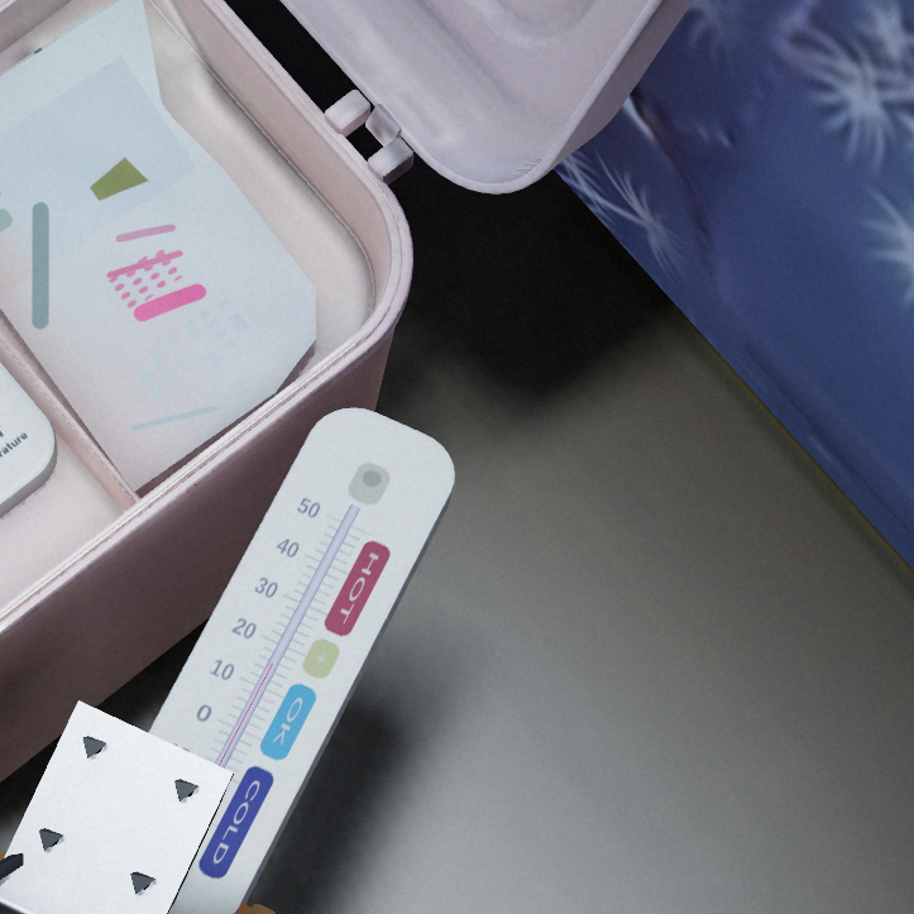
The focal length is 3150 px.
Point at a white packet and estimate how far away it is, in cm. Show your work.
Location: (163, 340)
Endpoints: (11, 69), (237, 419)
Span in pixels = √((237 − 11)² + (419 − 69)²) = 417 px
Real span ≈ 9.4 cm
Distance from the camera = focal length × real span / span in pixels = 3150 × 9.4 / 417 = 71.0 cm
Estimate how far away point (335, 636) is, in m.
0.608
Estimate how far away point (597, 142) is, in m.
0.786
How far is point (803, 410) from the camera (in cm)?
79.0
